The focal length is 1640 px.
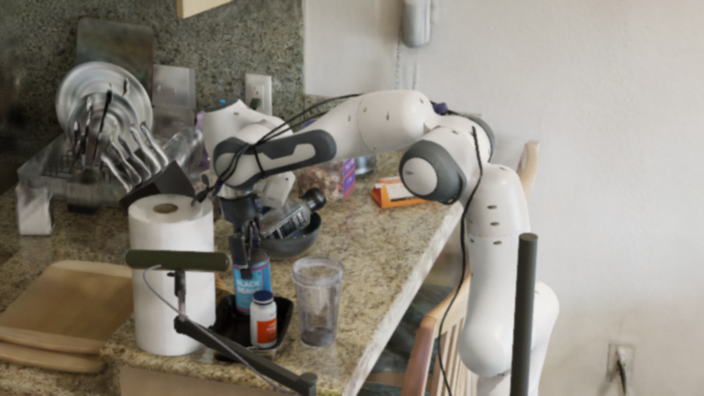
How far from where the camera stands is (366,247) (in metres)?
3.618

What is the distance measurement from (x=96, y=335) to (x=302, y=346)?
0.473 metres

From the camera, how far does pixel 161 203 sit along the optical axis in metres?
3.139

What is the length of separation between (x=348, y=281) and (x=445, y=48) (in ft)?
2.695

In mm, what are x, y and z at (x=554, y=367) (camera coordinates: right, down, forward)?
(529, 442, 4295)

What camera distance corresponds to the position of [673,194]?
4.010 m

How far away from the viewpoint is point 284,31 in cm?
411.8

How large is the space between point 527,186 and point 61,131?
4.476ft

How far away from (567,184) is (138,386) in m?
1.340

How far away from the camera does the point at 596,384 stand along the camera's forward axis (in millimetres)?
4279

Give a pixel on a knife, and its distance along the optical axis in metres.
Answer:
(141, 167), 3.741 metres

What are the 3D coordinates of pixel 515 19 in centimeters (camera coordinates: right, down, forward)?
(39.4, -42.9, 395.0)

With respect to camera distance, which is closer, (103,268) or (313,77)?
(103,268)

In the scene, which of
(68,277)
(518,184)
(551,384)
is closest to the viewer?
(518,184)

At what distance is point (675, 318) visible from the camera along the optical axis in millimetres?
4139

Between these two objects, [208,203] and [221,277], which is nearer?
[208,203]

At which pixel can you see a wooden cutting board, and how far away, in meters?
(51, 357), 3.351 meters

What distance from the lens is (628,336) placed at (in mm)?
4198

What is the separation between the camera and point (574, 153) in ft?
13.263

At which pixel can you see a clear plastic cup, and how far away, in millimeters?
(320, 298), 3151 millimeters
